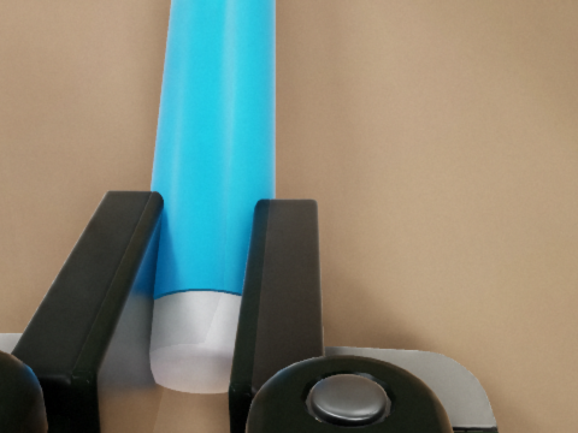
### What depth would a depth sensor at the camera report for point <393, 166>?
12.5 centimetres

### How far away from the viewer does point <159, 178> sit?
8.4 centimetres

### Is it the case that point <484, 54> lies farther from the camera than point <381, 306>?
yes

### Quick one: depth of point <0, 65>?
13.3 centimetres

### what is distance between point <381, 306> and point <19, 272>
5.7 centimetres

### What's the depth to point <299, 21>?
13.8 centimetres

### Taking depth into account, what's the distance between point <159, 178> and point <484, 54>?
7.7 centimetres

